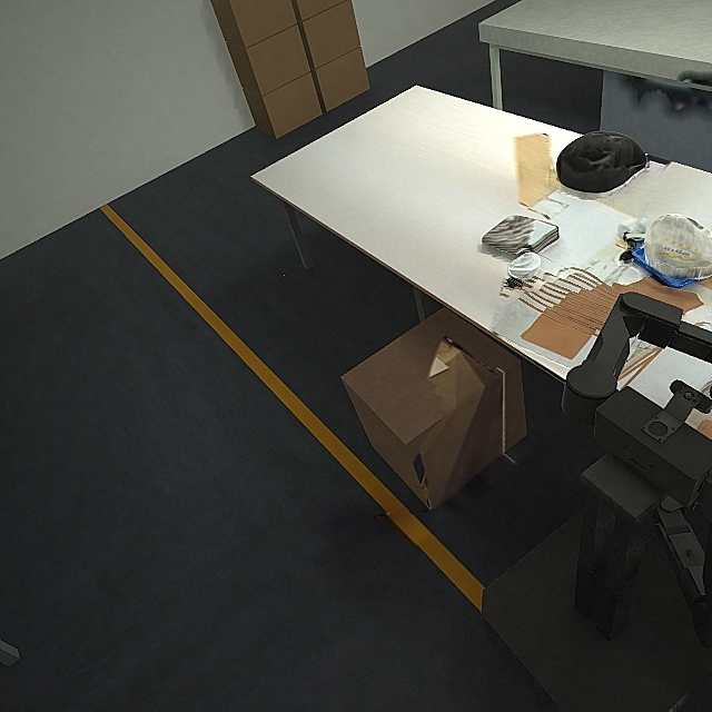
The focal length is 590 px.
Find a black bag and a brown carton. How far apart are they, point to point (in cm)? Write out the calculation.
Black bag: at (583, 165), depth ~ 274.2 cm
Brown carton: at (448, 373), depth ~ 242.7 cm
Difference in the image plane ~ 116.6 cm
Depth difference = 274.2 - 242.7 = 31.5 cm
Distance = sqrt(difference in the image plane**2 + depth difference**2) = sqrt(116.6**2 + 31.5**2) = 120.8 cm
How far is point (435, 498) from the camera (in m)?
2.61
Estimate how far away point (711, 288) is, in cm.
218.3
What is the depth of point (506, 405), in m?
2.53
